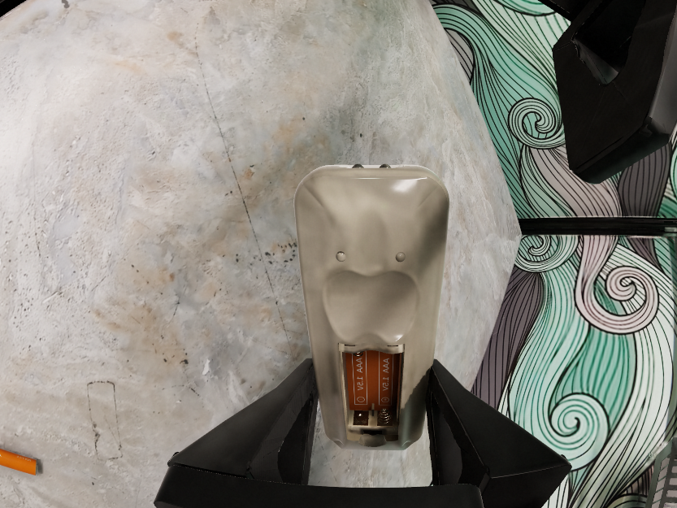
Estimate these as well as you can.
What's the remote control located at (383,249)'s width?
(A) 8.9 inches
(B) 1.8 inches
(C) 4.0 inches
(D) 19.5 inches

B

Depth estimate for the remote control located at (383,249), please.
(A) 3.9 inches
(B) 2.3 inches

A

